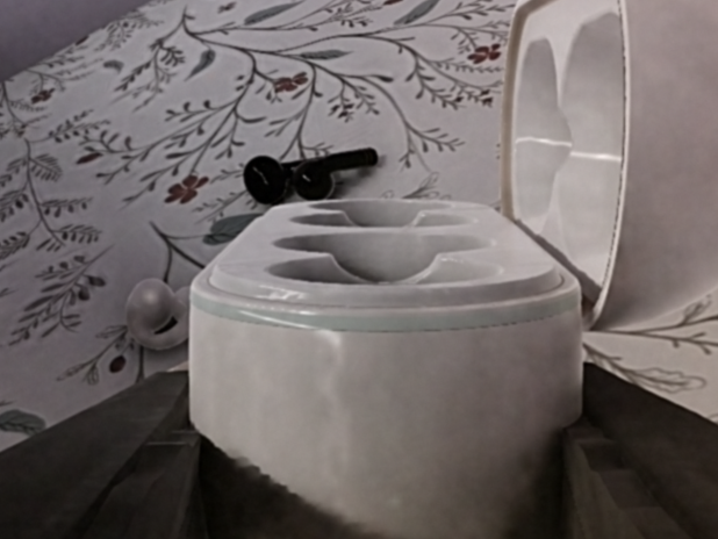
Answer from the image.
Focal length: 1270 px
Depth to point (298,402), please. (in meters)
0.068 m.
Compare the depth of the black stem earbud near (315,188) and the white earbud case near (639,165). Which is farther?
The black stem earbud.
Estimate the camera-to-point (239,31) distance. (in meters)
0.606 m.
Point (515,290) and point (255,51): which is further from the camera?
Point (255,51).
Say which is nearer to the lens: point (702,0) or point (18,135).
Point (702,0).
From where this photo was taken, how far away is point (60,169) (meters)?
0.550 m.
